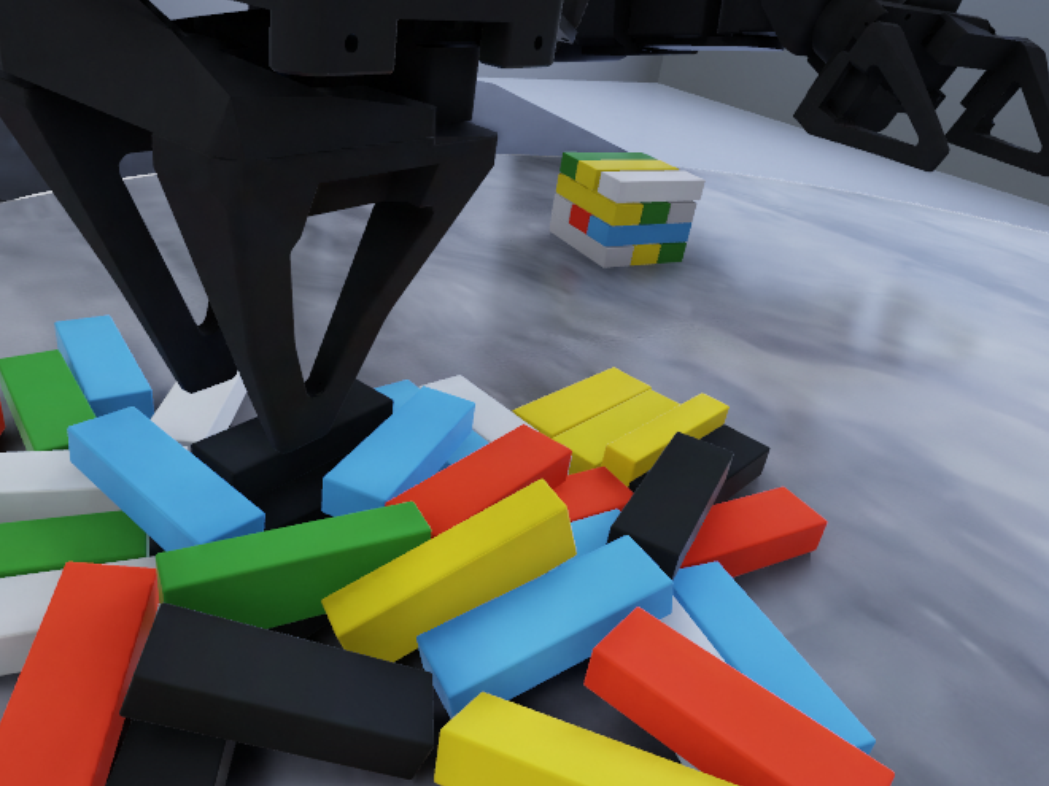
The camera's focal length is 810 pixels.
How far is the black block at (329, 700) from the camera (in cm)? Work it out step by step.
Physical size ~ 5.1 cm
Edges: (139, 658), (433, 724)
Size in pixels = sqrt((433 - 139)**2 + (724 - 658)**2) = 301 px
Distance from the camera = focal length * physical size / size in pixels = 810 * 5.1 / 301 = 13.7 cm
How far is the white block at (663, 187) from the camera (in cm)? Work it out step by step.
Physical size ~ 5.4 cm
Edges: (597, 187), (704, 187)
Size in pixels = 704 - 597 = 107 px
Distance from the camera = focal length * physical size / size in pixels = 810 * 5.4 / 107 = 40.9 cm
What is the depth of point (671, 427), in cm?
23.3
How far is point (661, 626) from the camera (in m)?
0.16
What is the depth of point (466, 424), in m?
0.22
